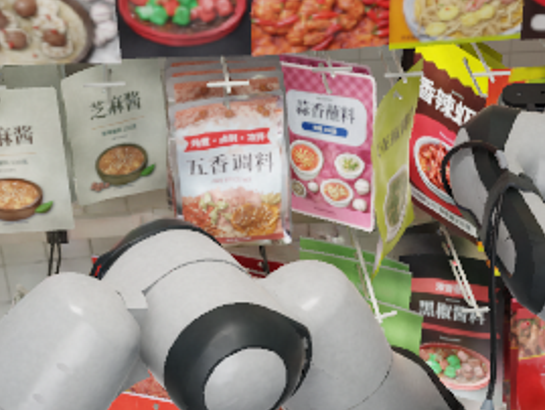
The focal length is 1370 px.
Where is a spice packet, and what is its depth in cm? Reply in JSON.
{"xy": [242, 157], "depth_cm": 145.9}
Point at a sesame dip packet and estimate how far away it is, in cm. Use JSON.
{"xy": [19, 165], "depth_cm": 148.0}
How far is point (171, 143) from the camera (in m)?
1.424
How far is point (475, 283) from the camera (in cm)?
171.5
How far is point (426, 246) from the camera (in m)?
1.757
